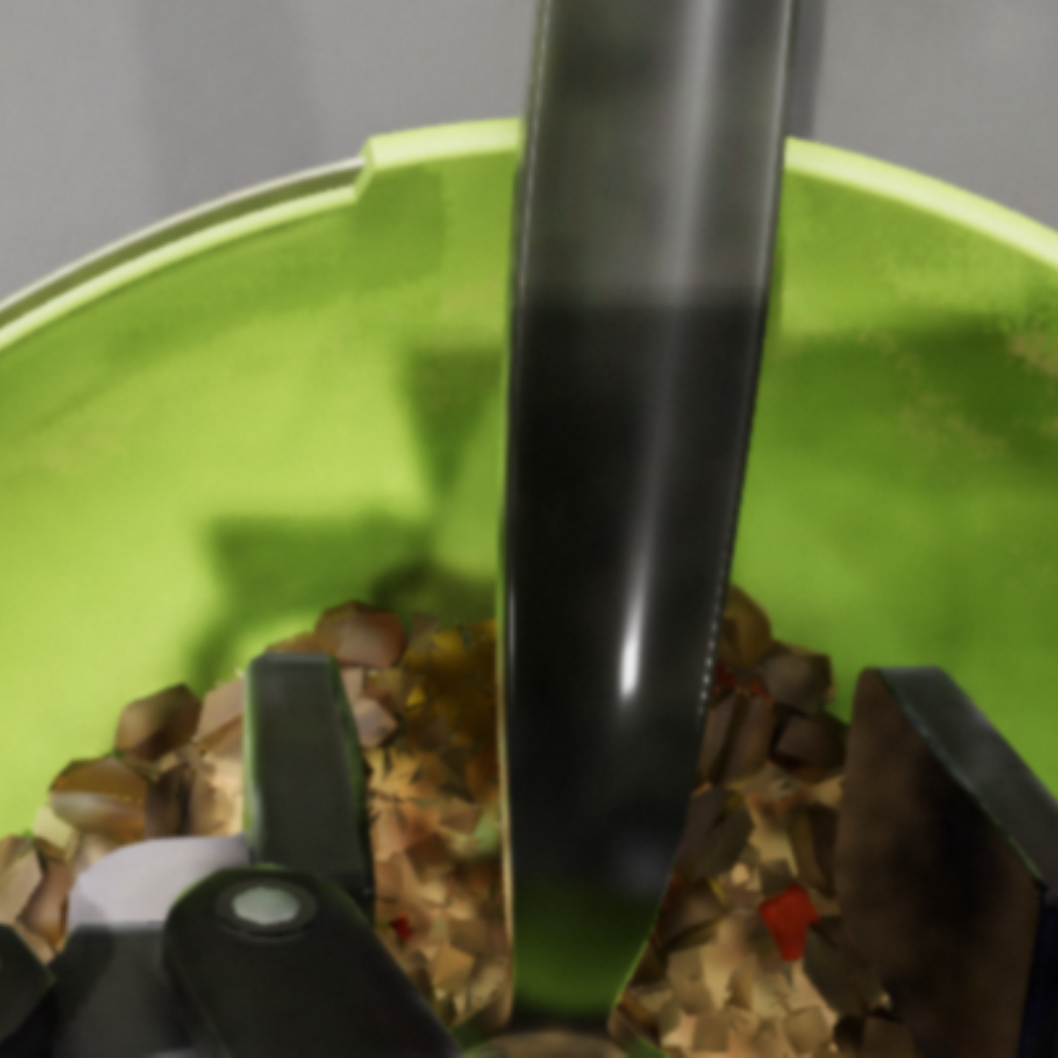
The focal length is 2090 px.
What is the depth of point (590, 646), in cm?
18.0
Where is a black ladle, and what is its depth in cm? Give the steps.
Location: (677, 51)
Edge pixels: (500, 411), (749, 435)
Size in pixels = sqrt((749 - 500)**2 + (435 - 411)**2) = 250 px
Real size ~ 2.1 cm
Depth = focal length * real size / size in pixels = 2090 * 2.1 / 250 = 17.6 cm
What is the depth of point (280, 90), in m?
0.27
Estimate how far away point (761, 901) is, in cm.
23.1
